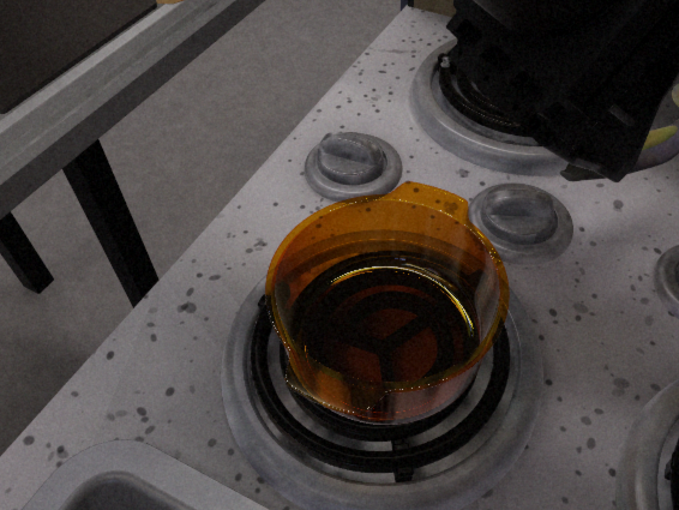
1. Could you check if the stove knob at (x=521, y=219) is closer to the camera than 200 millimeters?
no
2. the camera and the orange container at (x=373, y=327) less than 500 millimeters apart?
yes
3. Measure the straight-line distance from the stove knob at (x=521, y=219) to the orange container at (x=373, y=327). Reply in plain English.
Roughly 100 millimeters in a straight line.
